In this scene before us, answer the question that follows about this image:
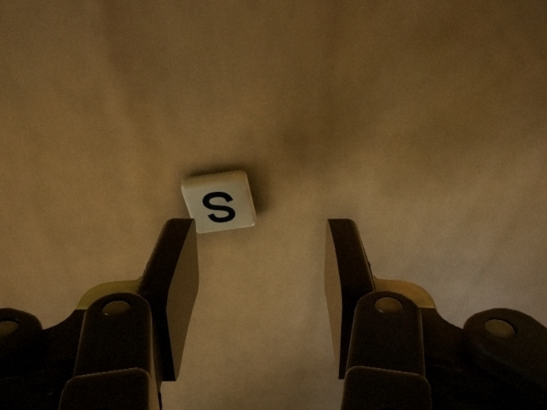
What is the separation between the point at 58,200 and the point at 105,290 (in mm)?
59

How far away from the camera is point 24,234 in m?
0.17

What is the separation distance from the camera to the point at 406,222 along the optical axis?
0.549 feet

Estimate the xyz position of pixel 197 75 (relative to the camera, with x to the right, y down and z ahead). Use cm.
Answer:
(-1.9, -3.3, 13.3)

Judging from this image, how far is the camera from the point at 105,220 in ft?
0.54

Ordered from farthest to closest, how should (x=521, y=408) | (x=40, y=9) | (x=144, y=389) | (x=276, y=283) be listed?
(x=276, y=283) > (x=40, y=9) > (x=521, y=408) > (x=144, y=389)

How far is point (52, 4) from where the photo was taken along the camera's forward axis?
4.77 inches

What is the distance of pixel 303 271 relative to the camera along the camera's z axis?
0.18 metres

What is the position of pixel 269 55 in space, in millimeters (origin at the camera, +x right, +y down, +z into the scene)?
(-1, -37, 130)

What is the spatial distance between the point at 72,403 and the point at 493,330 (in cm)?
6.7

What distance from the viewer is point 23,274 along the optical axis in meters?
0.18

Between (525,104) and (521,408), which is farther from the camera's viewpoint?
(525,104)

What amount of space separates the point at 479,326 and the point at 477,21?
0.08 metres

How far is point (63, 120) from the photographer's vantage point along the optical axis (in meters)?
0.14

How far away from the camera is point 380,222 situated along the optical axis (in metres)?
0.17

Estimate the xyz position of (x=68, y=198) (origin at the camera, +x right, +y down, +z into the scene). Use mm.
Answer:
(-62, -2, 158)

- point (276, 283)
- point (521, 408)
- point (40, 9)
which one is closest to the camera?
point (521, 408)

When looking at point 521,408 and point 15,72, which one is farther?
point 15,72

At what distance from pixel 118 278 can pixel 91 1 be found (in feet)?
0.31

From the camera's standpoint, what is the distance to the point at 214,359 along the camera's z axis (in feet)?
0.70

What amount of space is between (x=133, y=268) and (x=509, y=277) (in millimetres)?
132

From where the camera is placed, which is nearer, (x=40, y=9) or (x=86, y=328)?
(x=86, y=328)
